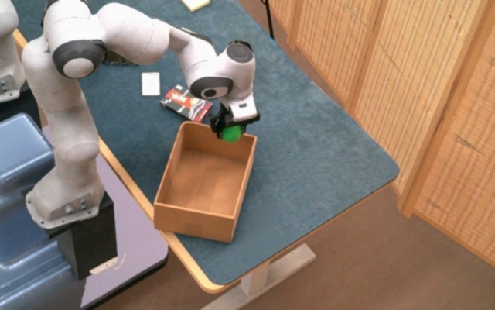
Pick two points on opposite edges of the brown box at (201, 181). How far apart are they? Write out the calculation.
Physical size ≈ 23.5 cm
Endpoints: (164, 171), (245, 193)
Size in the image = √((245 − 164)² + (193 − 171)²) = 84 px
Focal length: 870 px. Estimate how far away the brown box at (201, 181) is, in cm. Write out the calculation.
Depth = focal length × physical size ÷ size in the image = 870 × 23.5 ÷ 84 = 243.4 cm
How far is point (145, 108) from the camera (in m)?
2.72
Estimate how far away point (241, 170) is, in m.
2.61
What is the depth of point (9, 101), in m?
2.69
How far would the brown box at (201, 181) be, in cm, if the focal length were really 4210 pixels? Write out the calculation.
Depth = focal length × physical size ÷ size in the image = 4210 × 23.5 ÷ 84 = 1177.8 cm
